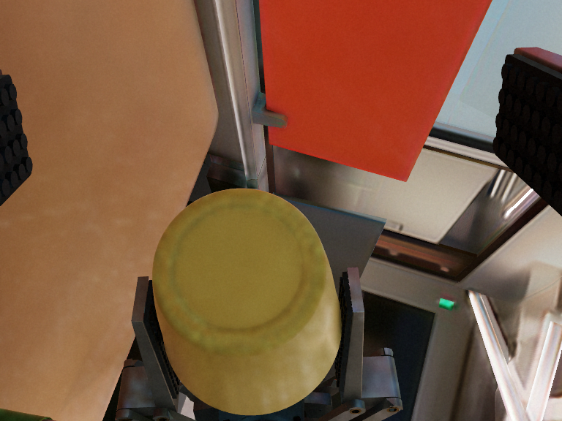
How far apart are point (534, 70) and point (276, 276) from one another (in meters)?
0.10

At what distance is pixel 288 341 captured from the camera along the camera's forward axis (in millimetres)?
175

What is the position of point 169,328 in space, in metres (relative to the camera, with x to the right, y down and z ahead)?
(-0.034, 0.036, 0.180)

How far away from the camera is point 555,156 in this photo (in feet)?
0.31

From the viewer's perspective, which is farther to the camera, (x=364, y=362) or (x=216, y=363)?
(x=364, y=362)

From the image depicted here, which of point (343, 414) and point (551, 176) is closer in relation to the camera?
point (551, 176)

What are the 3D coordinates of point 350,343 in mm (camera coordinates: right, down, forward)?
(30, 56, 252)

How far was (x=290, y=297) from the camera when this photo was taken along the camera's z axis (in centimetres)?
17.6

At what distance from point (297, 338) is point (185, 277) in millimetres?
38

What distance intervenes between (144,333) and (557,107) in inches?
7.48

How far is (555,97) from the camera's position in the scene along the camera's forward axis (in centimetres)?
9.3

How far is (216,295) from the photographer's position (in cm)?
17.6

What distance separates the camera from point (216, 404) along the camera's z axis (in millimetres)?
237

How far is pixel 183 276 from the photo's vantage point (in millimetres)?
178

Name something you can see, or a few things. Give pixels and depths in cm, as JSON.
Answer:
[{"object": "yellow plastic cup", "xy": [242, 252], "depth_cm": 18.1}]

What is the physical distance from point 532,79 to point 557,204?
22 millimetres

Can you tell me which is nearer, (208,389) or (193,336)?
(193,336)

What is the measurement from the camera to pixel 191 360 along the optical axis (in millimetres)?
190
